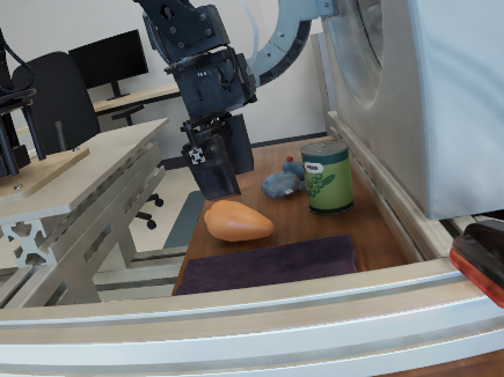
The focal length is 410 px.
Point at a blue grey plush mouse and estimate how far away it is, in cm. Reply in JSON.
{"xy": [292, 172], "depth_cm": 42.7}
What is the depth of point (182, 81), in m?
0.30
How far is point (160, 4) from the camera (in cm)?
27.1
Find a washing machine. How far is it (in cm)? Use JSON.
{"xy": [442, 109], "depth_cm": 19.3}
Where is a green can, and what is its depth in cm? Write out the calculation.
Pixel: (323, 178)
Edges: (304, 180), (350, 176)
Span in the image = √((350 − 304)² + (180 − 176)²) = 46 px
Real span ≈ 4.1 cm
Depth = focal length × real span ÷ span in the image = 410 × 4.1 ÷ 46 = 36.5 cm
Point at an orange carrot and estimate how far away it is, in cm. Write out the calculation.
Pixel: (229, 228)
Edges: (203, 218), (273, 225)
Span in the image = √((273 − 203)² + (225 − 218)²) = 70 px
Real span ≈ 5.8 cm
Depth = focal length × real span ÷ span in the image = 410 × 5.8 ÷ 70 = 34.0 cm
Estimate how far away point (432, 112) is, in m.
0.20
